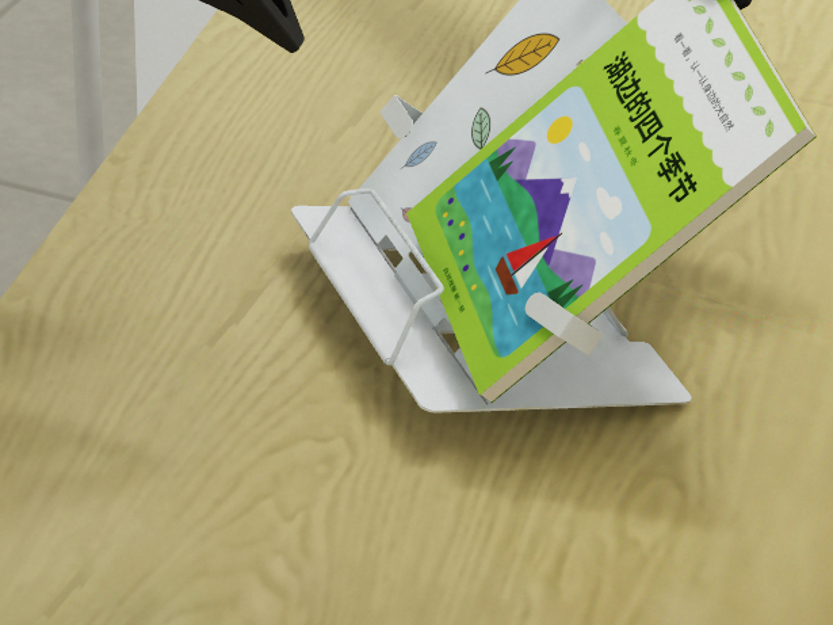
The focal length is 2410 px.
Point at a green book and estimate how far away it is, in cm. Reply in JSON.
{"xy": [694, 105], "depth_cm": 121.6}
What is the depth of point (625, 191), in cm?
121.8
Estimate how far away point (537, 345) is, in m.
1.21
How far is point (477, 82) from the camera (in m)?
1.35
